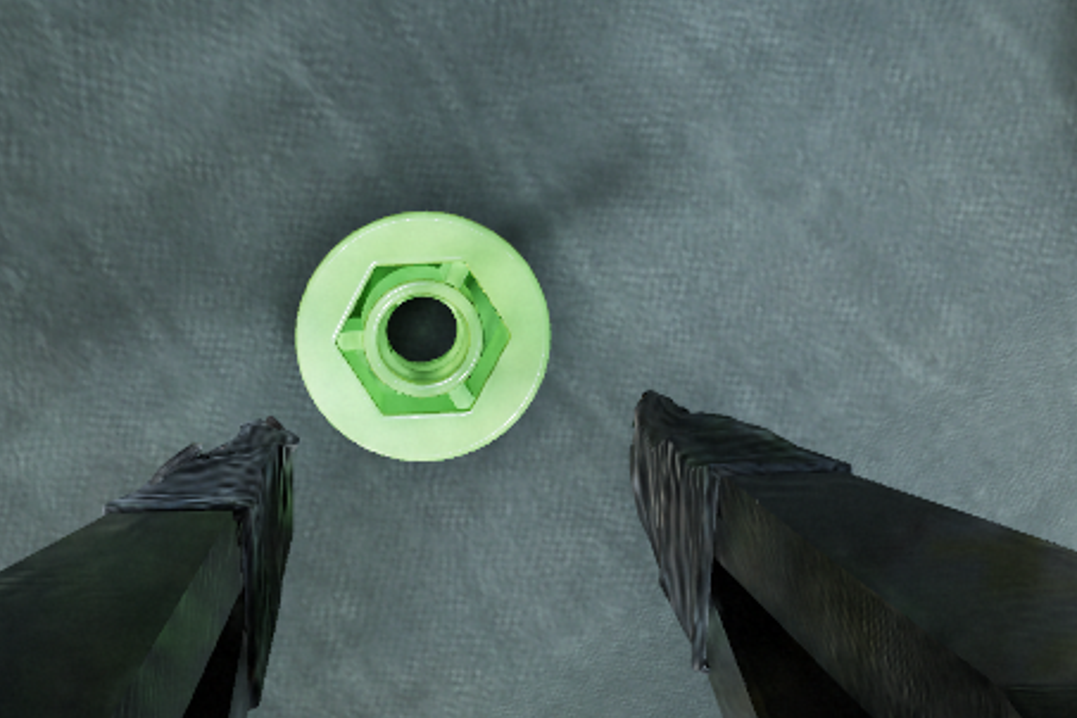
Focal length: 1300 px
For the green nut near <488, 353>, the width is 3 centimeters.
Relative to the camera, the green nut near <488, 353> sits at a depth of 18 centimeters.
